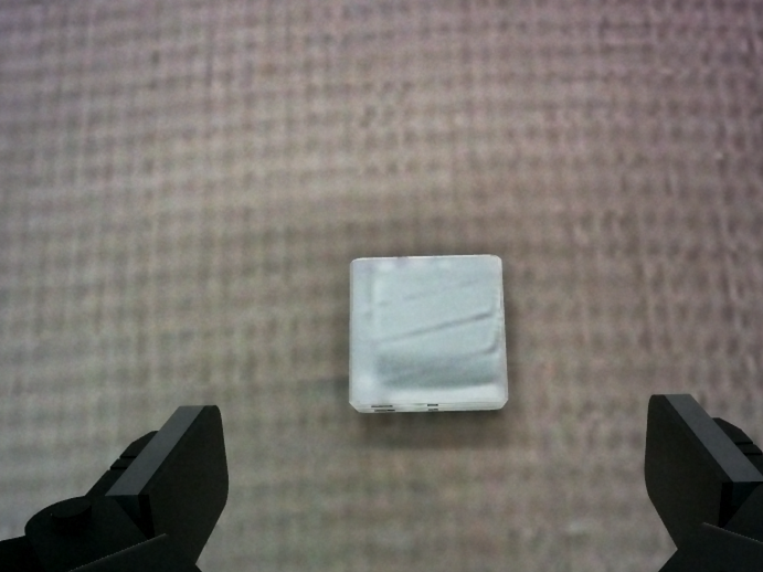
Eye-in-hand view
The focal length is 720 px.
Can I get the width of the white charger block (cm)? Answer in a sentence.
I'd put it at 5.1 centimeters.
What distance is the white charger block from the camera at (cm)? Tell me briefly.
Roughly 23.6 centimeters.
